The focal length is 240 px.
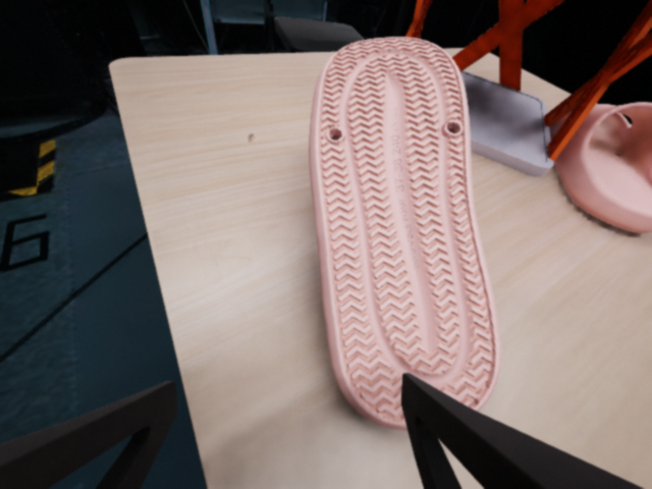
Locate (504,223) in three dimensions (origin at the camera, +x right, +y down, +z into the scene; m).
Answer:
(0.180, -0.021, 0.244)

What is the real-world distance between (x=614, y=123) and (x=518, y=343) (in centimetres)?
44.5

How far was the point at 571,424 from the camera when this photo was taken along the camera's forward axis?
0.15 meters

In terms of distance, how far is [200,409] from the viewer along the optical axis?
12.5cm

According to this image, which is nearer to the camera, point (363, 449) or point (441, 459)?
point (441, 459)

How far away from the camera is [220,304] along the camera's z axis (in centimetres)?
15.7

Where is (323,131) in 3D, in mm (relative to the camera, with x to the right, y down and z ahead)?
(-2, -70, 151)

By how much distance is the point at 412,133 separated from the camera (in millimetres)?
147

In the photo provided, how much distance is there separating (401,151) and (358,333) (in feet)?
0.36

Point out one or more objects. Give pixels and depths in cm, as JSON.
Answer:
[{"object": "shoe rack", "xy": [498, 132], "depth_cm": 33.2}]

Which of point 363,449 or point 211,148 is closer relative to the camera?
point 363,449

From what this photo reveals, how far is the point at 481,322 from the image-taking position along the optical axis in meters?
0.12

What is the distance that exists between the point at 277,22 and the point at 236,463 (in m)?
1.36

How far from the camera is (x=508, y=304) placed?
0.622 feet

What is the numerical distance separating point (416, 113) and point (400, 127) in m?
0.01

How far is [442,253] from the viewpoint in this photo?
0.428ft

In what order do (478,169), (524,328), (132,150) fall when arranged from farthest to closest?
(478,169) > (132,150) > (524,328)

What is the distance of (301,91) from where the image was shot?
0.34 metres
